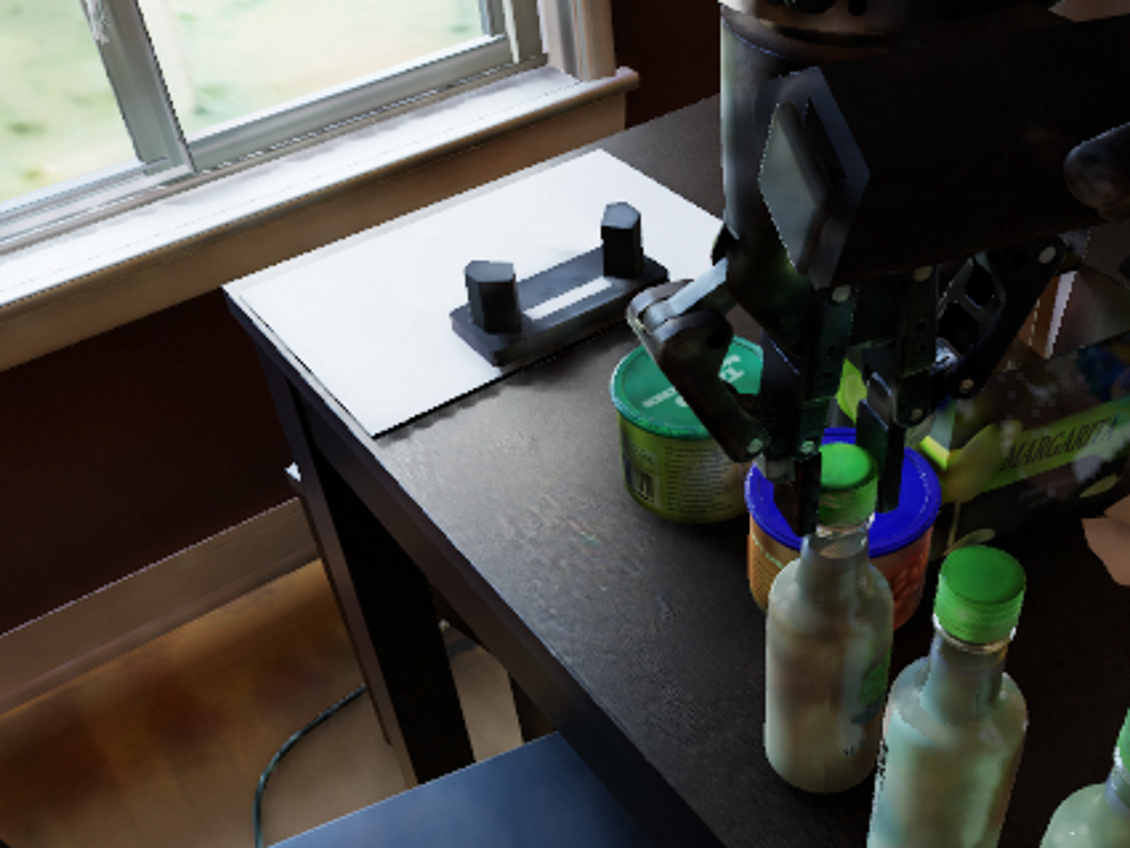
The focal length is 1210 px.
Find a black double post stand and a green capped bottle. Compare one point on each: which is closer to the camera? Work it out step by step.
Black double post stand: at (514, 312), depth ≈ 72.8 cm
Green capped bottle: at (937, 719), depth ≈ 40.2 cm
Compare the depths: 40.2 < 72.8
Closer: green capped bottle
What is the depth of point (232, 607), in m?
1.661
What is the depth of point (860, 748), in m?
0.486
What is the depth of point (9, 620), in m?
1.510
